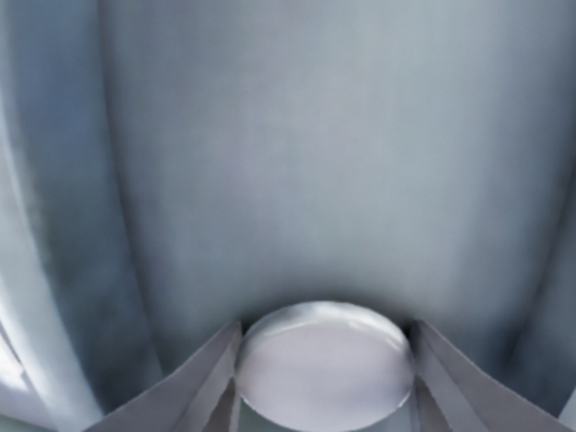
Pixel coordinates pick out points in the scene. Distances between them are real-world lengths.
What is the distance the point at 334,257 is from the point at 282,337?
0.071 feet

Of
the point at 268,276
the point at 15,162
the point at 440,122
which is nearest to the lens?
the point at 15,162

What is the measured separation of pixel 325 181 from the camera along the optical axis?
91 mm

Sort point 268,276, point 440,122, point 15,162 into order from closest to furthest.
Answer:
point 15,162
point 440,122
point 268,276

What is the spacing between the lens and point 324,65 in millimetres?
81

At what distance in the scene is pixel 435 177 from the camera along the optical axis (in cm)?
8.9

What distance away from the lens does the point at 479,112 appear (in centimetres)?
8.2

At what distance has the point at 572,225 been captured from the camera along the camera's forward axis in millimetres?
84

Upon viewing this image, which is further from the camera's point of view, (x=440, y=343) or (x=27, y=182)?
(x=440, y=343)

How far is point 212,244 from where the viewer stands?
102 millimetres

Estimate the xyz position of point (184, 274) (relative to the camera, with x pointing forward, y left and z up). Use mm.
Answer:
(107, 26, -14)

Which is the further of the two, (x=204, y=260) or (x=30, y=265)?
(x=204, y=260)

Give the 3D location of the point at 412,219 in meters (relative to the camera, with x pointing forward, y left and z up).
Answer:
(0.094, -0.027, -0.001)

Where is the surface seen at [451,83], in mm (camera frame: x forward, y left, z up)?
(79, -32, 27)

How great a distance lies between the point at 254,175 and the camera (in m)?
0.093

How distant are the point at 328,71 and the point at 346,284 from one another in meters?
0.050

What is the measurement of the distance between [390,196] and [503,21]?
1.73 inches

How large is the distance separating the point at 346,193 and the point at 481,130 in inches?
1.25

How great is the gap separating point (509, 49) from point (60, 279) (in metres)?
0.099

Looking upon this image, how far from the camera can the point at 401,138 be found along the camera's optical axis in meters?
0.086

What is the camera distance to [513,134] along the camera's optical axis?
0.272 ft

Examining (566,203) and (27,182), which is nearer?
(27,182)

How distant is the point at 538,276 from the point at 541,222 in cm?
1.7
